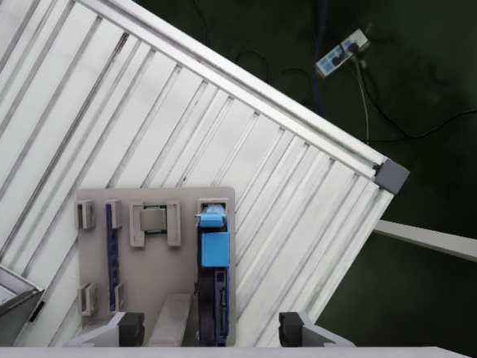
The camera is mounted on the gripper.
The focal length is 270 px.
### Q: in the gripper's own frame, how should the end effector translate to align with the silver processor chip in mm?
Left: 78mm, then up: 35mm.

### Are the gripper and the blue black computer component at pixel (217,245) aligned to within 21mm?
No.

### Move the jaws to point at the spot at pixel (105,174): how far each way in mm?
Left: 149mm, then up: 93mm.

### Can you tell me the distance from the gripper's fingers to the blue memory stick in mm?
220mm.

